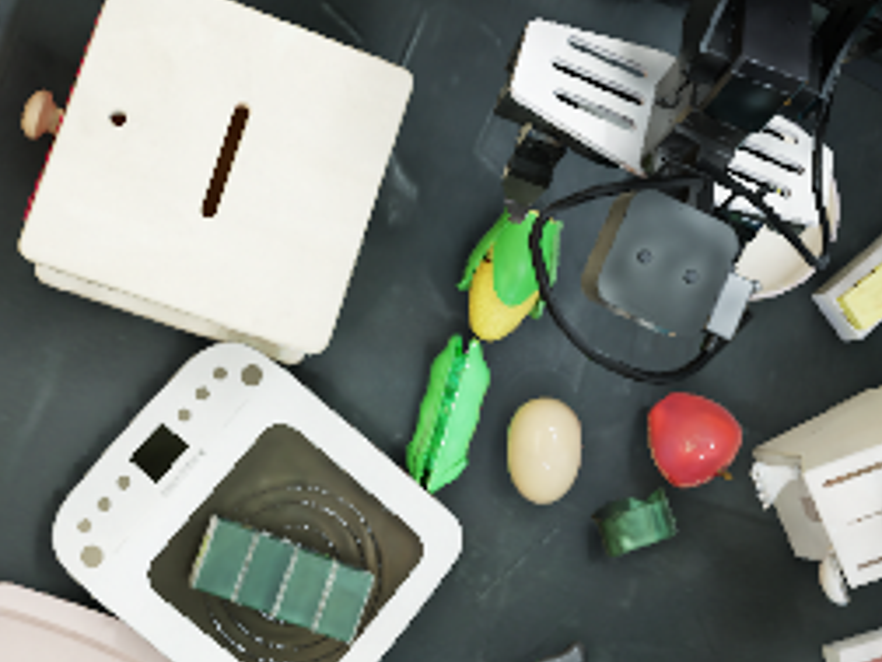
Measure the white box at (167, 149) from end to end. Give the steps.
True size ~ 17.8 cm
Edge pixels: (28, 103), (368, 216)
Apparent size = sqrt((368 - 28)**2 + (216 - 103)**2) = 358 px
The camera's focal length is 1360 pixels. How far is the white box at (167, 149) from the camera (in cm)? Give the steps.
Distance = focal length * true size / apparent size = 1360 * 17.8 / 358 = 67.6 cm
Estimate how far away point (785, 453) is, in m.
0.801
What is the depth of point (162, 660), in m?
0.734
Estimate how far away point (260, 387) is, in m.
0.732
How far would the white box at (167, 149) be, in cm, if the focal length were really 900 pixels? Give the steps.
Distance = focal length * true size / apparent size = 900 * 17.8 / 358 = 44.7 cm
